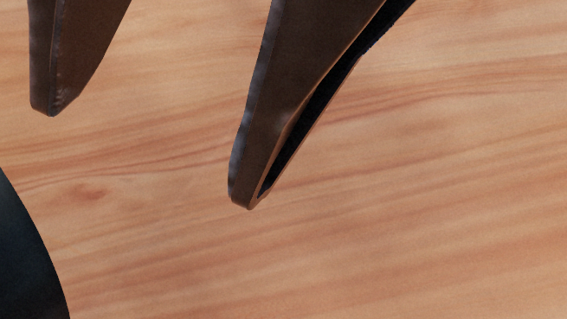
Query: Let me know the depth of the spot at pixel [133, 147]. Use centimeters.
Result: 67.1 centimetres.
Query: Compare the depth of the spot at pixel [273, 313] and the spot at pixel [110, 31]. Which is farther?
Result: The spot at pixel [273, 313].
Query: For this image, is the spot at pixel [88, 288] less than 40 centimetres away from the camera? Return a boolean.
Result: False
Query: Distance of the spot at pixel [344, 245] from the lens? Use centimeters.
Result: 64.6 centimetres.
